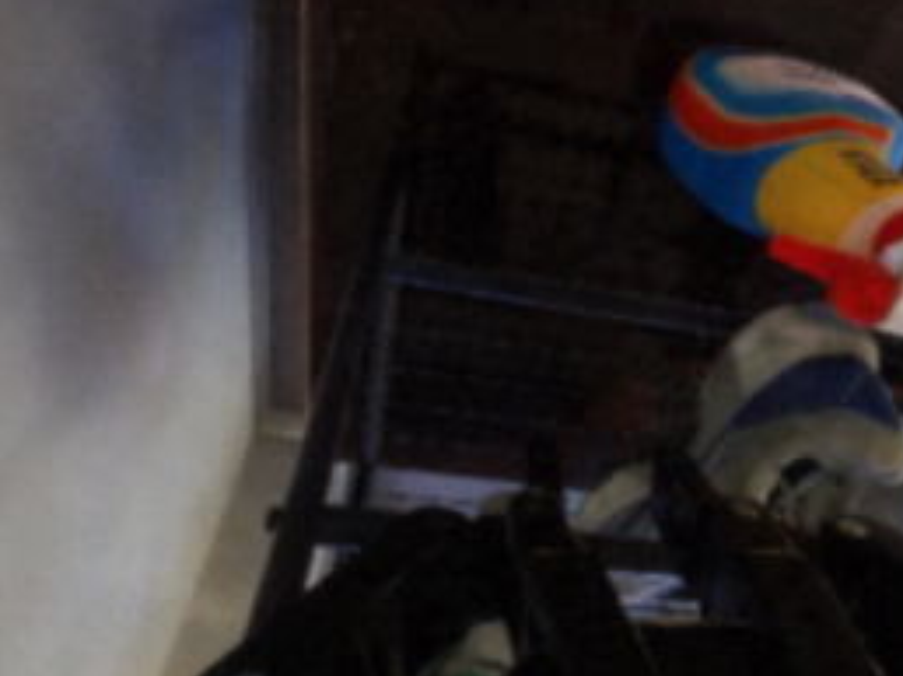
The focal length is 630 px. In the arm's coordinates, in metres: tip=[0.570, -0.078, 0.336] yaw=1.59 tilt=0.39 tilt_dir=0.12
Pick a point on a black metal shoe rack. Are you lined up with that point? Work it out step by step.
Black metal shoe rack: pixel (341, 530)
Where the gripper would land: (524, 109)
Error right in the image ~ -0.079 m
Error up in the image ~ -0.039 m
Image right, in the arm's axes = (cos(yaw), sin(yaw)) = (cos(1.59), sin(1.59)) = (-0.019, 1.000)
Image up, in the arm's axes = (-sin(yaw), cos(yaw)) = (-1.000, -0.019)
Move = error right * image right + error up * image up = -0.079 * (-0.019, 1.000) + (-0.039) * (-1.000, -0.019) = (0.041, -0.078) m
Goal = tip + move = (0.570, -0.078) + (0.041, -0.078) = (0.611, -0.156) m
Distance to move = sqrt(0.041**2 + (-0.078)**2) = 0.088 m
Lined up (within 0.02 m)? 0.088 >= 0.02, so no
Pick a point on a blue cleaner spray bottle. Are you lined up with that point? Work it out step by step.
Blue cleaner spray bottle: pixel (750, 127)
Where the gripper would land: (524, 109)
Error right in the image ~ 0.105 m
Error up in the image ~ 0.028 m (measured parallel to the ground, though from here the point appears below the landing spot)
Image right, in the arm's axes = (cos(yaw), sin(yaw)) = (cos(1.59), sin(1.59)) = (-0.019, 1.000)
Image up, in the arm's axes = (-sin(yaw), cos(yaw)) = (-1.000, -0.019)
Move = error right * image right + error up * image up = 0.105 * (-0.019, 1.000) + 0.028 * (-1.000, -0.019) = (-0.030, 0.104) m
Goal = tip + move = (0.570, -0.078) + (-0.030, 0.104) = (0.540, 0.026) m
Distance to move = sqrt((-0.030)**2 + 0.104**2) = 0.108 m
Lined up (within 0.02 m)? 0.108 >= 0.02, so no
